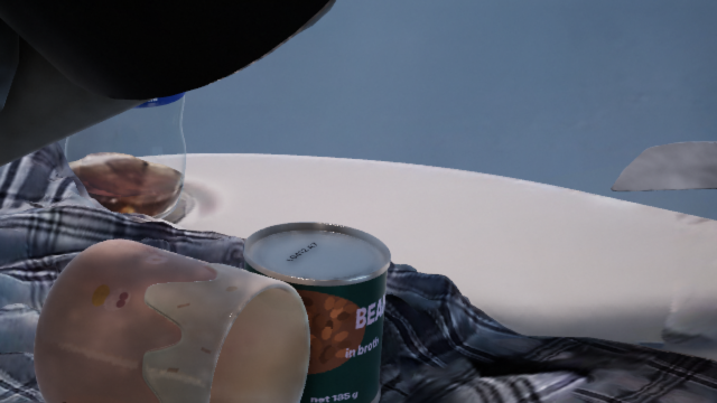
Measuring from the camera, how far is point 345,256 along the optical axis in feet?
3.641

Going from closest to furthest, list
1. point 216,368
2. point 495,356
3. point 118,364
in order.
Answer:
1. point 118,364
2. point 216,368
3. point 495,356

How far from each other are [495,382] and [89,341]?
212 millimetres

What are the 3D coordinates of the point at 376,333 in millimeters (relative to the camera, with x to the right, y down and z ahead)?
(8, 59, 1106)

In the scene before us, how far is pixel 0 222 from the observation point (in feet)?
4.002

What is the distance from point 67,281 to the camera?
1.047 meters

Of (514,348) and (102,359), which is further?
(514,348)

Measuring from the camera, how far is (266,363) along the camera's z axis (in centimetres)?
108.6

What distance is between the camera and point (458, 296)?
3.919 feet

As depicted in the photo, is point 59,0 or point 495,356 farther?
point 495,356

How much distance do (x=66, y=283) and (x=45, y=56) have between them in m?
0.592

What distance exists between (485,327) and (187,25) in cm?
77.6

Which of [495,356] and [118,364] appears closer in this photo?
[118,364]

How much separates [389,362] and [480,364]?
0.045m

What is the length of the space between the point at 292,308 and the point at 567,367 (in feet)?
0.547

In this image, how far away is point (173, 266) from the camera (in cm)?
104.5

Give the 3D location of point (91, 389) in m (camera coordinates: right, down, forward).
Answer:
(-0.113, 0.079, 1.036)

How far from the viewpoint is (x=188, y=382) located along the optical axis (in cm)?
100.9

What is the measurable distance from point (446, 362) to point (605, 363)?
3.05 inches

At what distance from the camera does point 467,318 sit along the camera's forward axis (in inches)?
46.86

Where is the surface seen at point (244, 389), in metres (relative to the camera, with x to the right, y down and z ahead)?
(-0.050, 0.083, 1.088)

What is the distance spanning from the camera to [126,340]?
102.5cm

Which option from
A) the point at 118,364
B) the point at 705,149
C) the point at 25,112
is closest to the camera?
the point at 25,112
